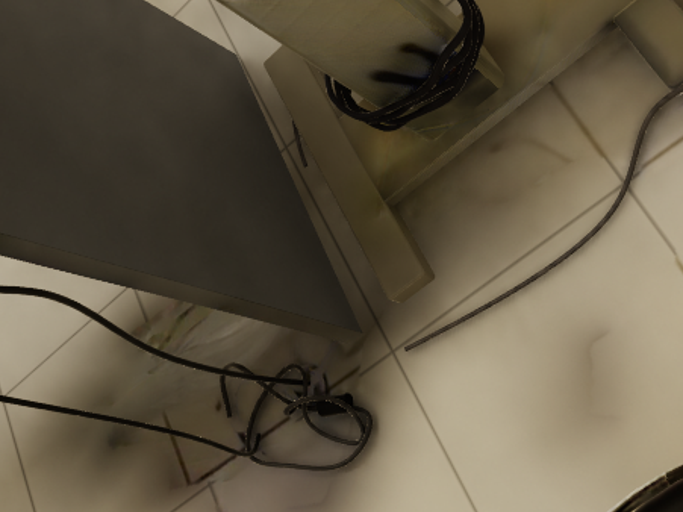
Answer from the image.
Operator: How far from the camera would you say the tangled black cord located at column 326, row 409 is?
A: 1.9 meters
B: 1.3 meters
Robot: B
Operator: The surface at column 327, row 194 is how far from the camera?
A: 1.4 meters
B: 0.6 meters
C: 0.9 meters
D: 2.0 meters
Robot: A
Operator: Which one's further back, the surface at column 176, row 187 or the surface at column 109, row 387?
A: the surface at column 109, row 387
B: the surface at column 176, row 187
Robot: A
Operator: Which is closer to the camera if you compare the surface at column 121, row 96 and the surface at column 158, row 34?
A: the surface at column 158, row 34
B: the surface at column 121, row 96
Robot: B
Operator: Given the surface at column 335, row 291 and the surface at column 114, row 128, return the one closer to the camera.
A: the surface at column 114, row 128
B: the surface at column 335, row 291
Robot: A
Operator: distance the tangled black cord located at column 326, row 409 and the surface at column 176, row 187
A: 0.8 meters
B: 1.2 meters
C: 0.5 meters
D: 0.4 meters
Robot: D
